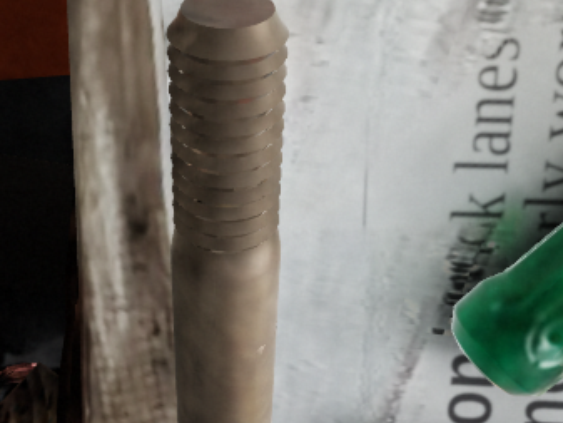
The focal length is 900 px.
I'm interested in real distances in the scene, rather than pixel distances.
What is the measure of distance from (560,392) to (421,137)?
0.057 m

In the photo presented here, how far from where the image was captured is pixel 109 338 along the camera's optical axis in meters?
0.166

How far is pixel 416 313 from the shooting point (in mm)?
163

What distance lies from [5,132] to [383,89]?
0.809m

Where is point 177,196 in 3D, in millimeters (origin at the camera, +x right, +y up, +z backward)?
(-7, 1, -63)

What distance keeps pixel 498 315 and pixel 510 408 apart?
1.28 inches

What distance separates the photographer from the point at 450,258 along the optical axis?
159 millimetres

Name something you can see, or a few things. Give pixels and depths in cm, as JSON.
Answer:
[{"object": "motor rotor", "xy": [216, 178], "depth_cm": 6.0}]

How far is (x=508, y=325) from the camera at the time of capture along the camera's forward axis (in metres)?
0.146

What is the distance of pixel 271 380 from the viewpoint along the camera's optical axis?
0.075 metres

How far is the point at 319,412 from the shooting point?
0.558 feet

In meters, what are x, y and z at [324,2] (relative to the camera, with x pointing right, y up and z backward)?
(0.007, 0.033, -0.142)

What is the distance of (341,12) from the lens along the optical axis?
5.62 inches

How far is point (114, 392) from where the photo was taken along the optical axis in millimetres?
170

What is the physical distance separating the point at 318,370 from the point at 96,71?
6.7 centimetres
